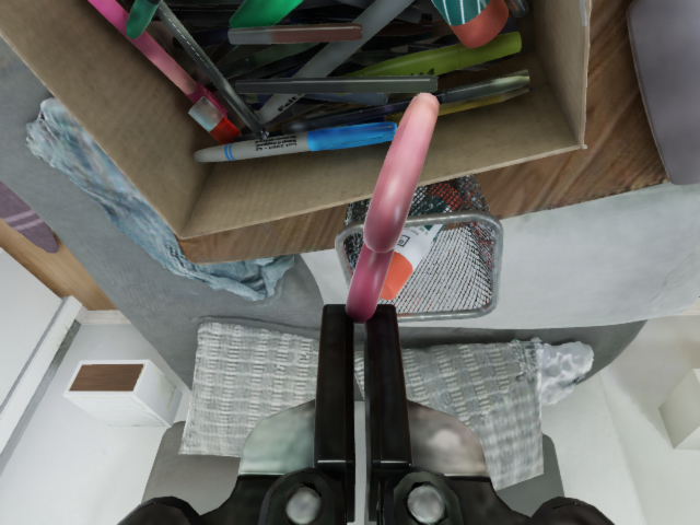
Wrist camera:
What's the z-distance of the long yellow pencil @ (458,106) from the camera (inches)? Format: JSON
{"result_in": 9.9}
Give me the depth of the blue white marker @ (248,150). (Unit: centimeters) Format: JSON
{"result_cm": 28.8}
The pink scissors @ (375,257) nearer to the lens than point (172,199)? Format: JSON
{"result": true}
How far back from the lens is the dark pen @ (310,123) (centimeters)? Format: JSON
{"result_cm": 26.8}
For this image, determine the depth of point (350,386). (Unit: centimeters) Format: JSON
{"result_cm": 8.3}
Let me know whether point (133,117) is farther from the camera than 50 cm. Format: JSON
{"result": false}
